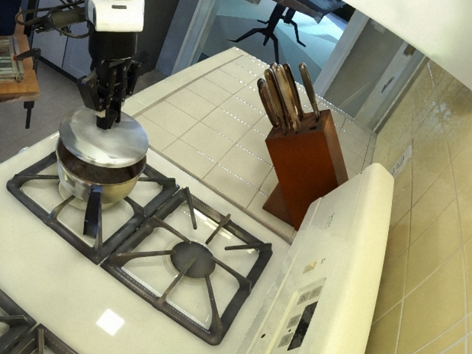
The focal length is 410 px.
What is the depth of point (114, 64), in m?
0.596
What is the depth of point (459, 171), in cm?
50.9
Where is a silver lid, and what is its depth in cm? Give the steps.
Pixel: (133, 142)
Endpoints: (59, 133), (148, 141)
Apparent size = sqrt((148 - 59)**2 + (141 - 133)**2) = 89 px
True size ~ 15.6 cm
Depth = focal length * true size / apparent size = 410 * 15.6 / 89 = 71.9 cm
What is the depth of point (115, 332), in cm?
55.1
